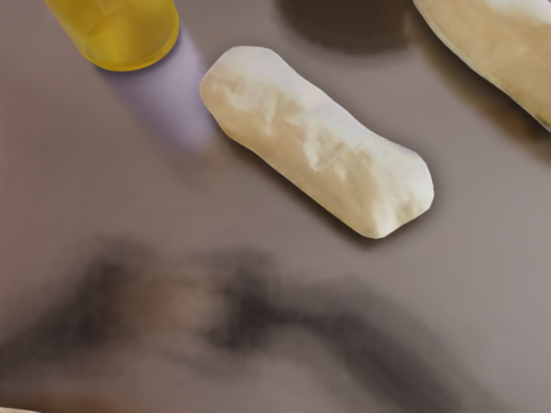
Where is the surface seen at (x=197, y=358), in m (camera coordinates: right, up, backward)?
(-0.036, -0.070, -0.160)

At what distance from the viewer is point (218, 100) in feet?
0.607

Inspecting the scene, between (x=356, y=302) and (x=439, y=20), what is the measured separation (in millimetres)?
165

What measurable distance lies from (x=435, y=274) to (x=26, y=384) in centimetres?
19.9

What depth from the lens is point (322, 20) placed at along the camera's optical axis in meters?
0.228

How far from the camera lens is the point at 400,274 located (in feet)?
0.537

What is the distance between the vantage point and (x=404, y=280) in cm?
16.2

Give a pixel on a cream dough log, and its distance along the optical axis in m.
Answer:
(308,148), 0.163 m

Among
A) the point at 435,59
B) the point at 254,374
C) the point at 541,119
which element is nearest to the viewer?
the point at 254,374

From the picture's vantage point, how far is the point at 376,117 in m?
0.196

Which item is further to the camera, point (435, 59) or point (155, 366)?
point (435, 59)

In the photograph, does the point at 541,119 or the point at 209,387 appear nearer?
the point at 209,387

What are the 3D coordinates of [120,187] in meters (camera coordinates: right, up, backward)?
(-0.088, 0.011, -0.198)

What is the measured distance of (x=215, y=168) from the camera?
19.6 centimetres

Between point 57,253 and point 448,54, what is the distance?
250mm

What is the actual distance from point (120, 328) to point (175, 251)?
0.044 meters

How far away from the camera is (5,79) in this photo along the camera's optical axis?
9.46 inches

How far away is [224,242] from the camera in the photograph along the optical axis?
0.179 metres
